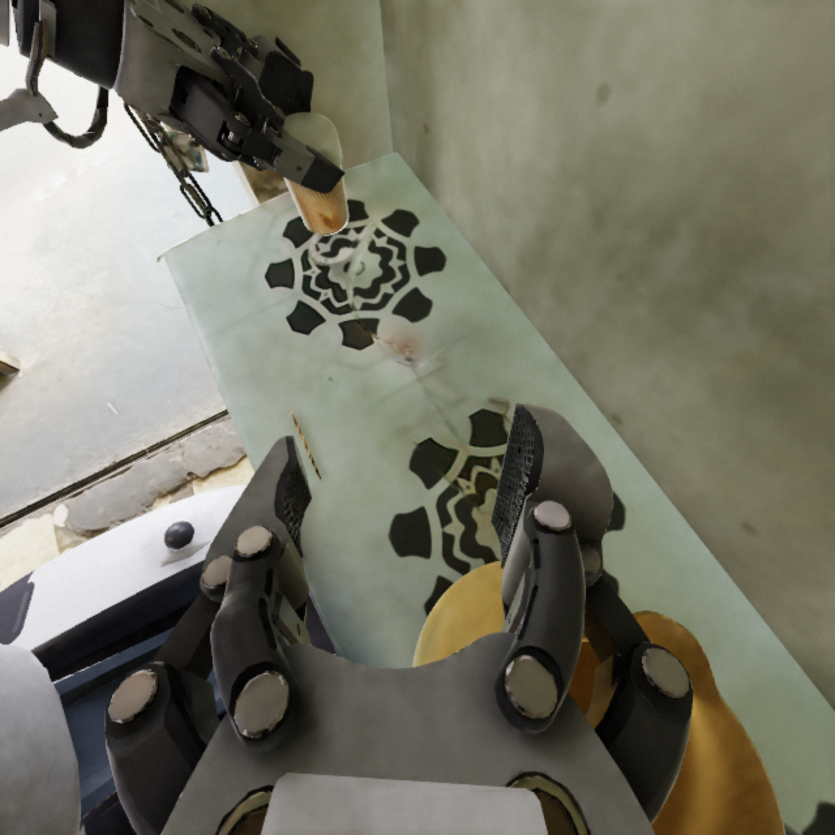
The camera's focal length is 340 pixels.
Q: Point (495, 26) sideways from the fingers: how far?
A: left by 6 centimetres B: right by 6 centimetres
A: B
Q: how far r the fingers from the dark metal chain at (155, 124)
A: 67 centimetres B: 17 centimetres C: 27 centimetres D: 42 centimetres
A: D
Q: Would the hand remain short of point (433, 75) following a 50 centimetres forward move along its axis?
A: No B: Yes
A: A
Q: What's the spacing between the jaw tips and point (624, 303)?
A: 17 centimetres B: 33 centimetres C: 129 centimetres D: 66 centimetres
A: A
Q: How much further along its pointing direction must the tool tip go to reach the level of point (495, 26)?
A: 34 centimetres B: 97 centimetres C: 20 centimetres D: 58 centimetres
A: C
Q: Lateral shift needed to align the end effector with point (433, 75)?
A: right by 3 centimetres B: left by 3 centimetres
A: A
